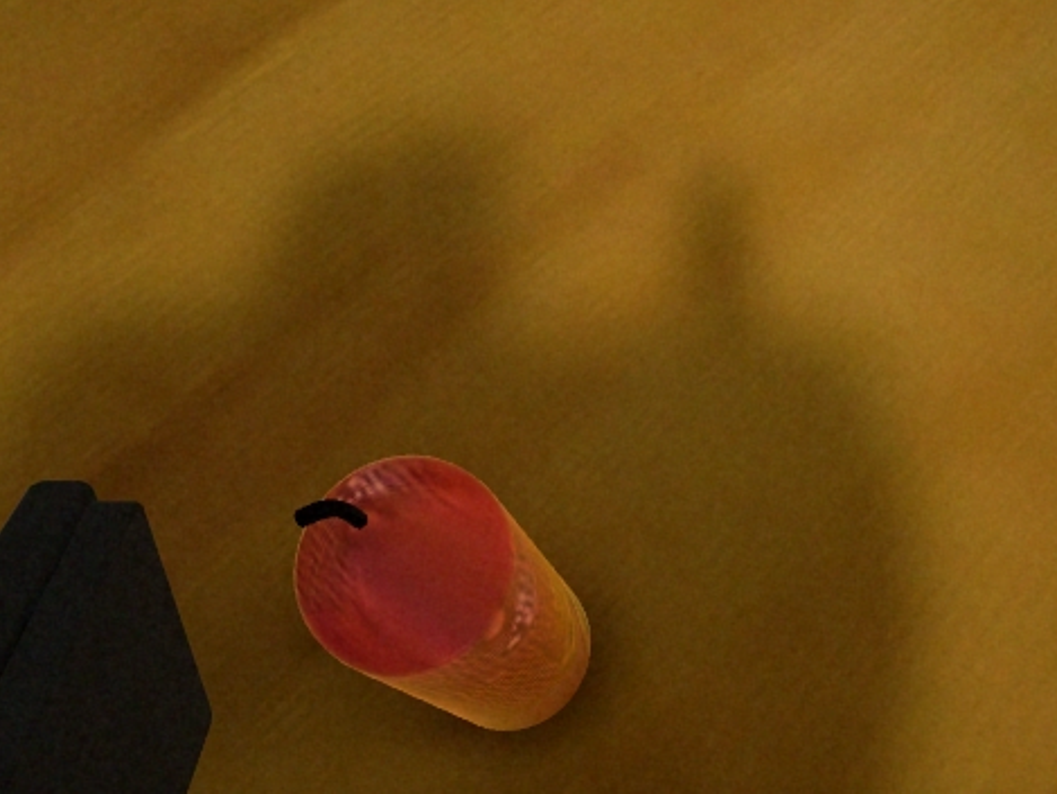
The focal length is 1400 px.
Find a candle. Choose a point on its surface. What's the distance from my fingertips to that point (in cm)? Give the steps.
Where the fingertips would meet: pixel (634, 611), depth ≈ 9.5 cm
Candle: pixel (427, 583), depth ≈ 15.6 cm
Ahead = object depth − fingertip depth = 15.6 − 9.5 = 6.1 cm
Right of the fingertips ≈ -2.7 cm
Down from the fingertips ≈ 1.3 cm
Straight-line distance = √(ahead² + right² + down²) = √(6.1² + (-2.7)² + 1.3²) = 6.8 cm
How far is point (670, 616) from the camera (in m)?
0.230
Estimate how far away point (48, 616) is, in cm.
8.0
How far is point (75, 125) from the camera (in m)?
0.274
